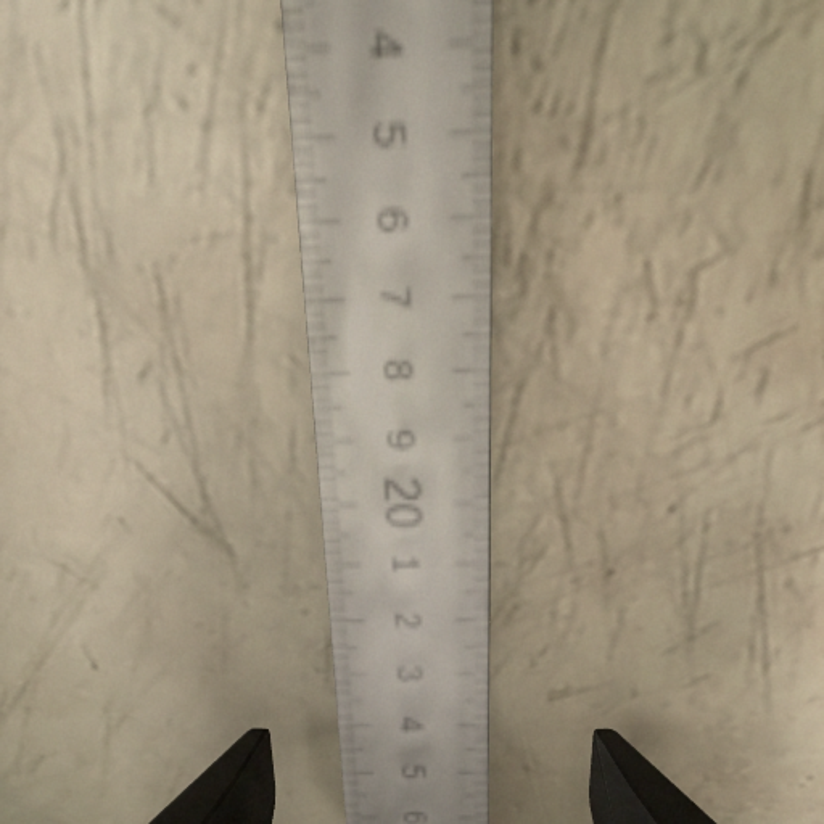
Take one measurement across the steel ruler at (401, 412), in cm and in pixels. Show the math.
Real span ≈ 2.5 cm
Edge pixels: (314, 412), (490, 412)
Span in pixels = 490 − 314 = 176 px
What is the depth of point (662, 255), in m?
0.08
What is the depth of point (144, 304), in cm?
8.6
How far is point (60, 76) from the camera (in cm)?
7.8
